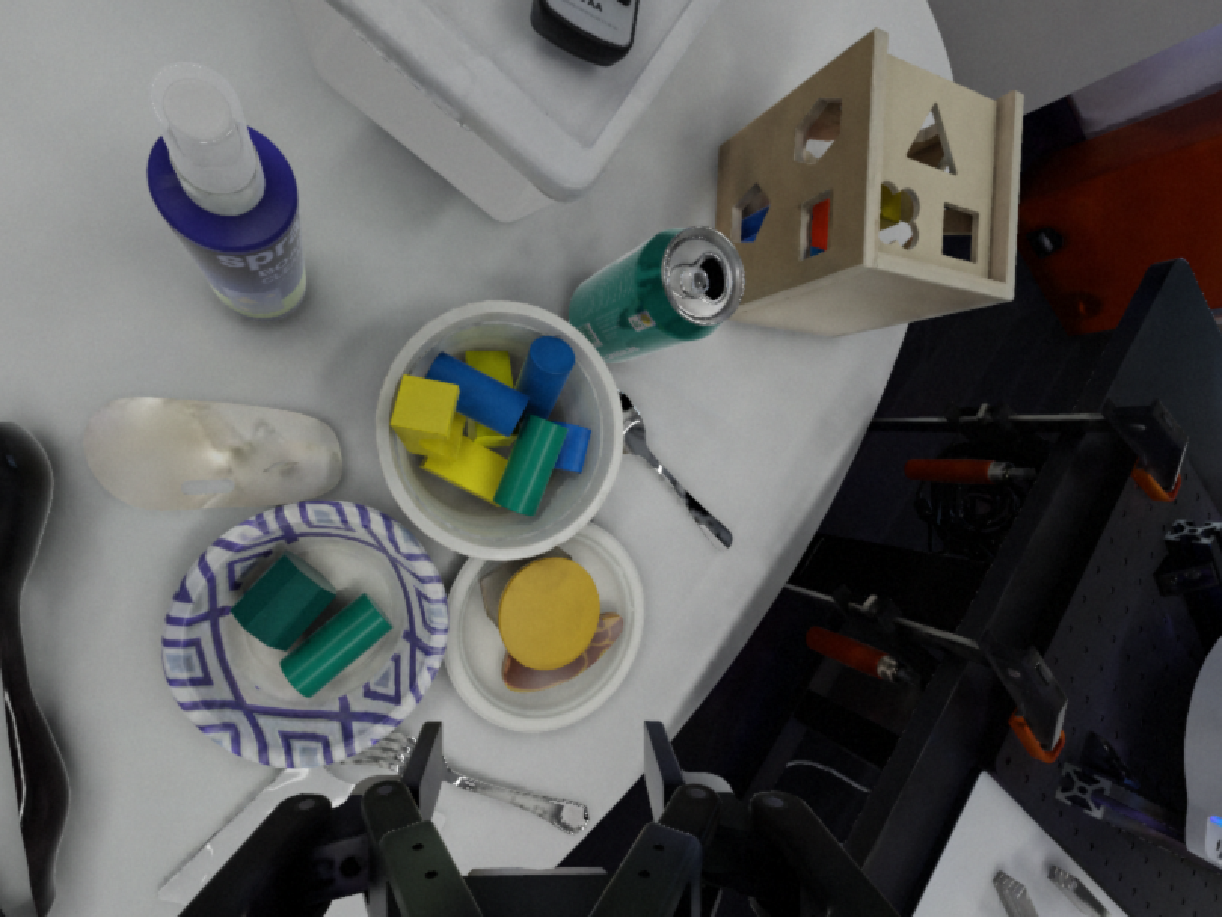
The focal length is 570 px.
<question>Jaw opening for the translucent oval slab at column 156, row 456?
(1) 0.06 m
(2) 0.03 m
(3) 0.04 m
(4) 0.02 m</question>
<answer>1</answer>
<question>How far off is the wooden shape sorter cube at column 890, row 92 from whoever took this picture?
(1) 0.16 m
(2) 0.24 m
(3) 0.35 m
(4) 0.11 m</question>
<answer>3</answer>
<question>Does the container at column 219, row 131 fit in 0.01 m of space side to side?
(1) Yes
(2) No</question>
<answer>2</answer>
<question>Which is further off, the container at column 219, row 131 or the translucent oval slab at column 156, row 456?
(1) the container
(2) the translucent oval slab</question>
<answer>2</answer>
